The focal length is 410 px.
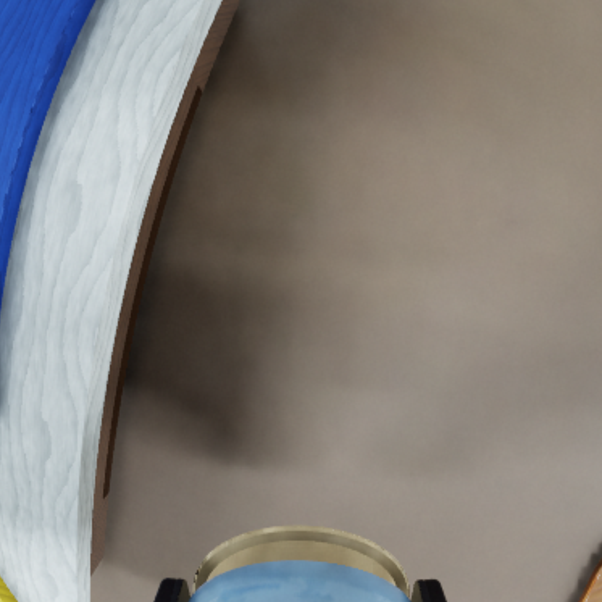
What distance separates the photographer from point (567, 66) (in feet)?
0.54

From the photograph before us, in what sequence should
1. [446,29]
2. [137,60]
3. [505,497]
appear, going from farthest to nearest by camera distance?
1. [505,497]
2. [446,29]
3. [137,60]

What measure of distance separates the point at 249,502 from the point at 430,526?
0.10 meters

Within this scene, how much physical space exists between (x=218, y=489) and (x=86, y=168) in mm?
159

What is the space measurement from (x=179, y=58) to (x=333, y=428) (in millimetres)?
158

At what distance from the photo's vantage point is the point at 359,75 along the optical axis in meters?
0.16

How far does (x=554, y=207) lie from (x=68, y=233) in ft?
0.67

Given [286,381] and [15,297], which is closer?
[15,297]

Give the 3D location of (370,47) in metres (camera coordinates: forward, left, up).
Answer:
(0.163, -0.031, 0.116)

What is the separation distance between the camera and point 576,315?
181mm

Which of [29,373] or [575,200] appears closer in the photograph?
[29,373]

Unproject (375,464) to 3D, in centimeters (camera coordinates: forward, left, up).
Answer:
(18.6, -3.6, -7.8)

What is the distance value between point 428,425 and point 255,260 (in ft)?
0.36

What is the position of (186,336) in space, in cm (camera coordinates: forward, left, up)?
(17.8, 5.1, -1.6)

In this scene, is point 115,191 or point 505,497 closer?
point 115,191

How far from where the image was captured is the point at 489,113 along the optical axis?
0.17m

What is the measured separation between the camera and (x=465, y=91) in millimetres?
166

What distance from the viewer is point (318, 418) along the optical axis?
18.2 centimetres

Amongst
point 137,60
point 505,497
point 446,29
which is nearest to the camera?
point 137,60

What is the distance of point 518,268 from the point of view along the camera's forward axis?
0.581ft

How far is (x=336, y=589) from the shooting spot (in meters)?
0.07

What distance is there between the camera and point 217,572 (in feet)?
0.29

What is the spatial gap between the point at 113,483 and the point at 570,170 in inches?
11.31
